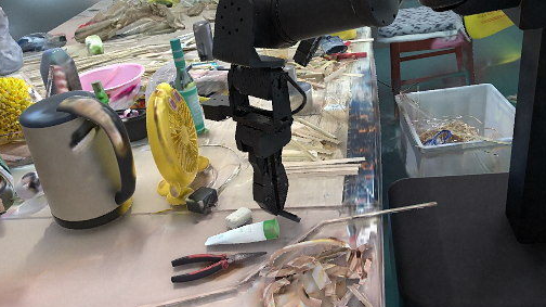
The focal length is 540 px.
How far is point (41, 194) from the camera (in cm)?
122.0
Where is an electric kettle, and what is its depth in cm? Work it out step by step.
Pixel: (100, 160)
Opposite edges: (61, 93), (106, 223)
Apparent size = √((106 − 61)² + (223 − 93)²) = 138 px
Physical size ≈ 26.2 cm
Distance = focal length × physical size / apparent size = 540 × 26.2 / 138 = 102.5 cm
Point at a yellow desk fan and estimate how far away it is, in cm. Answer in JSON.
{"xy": [165, 122], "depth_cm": 100.6}
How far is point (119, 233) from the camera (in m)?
1.038
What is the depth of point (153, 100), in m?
1.020
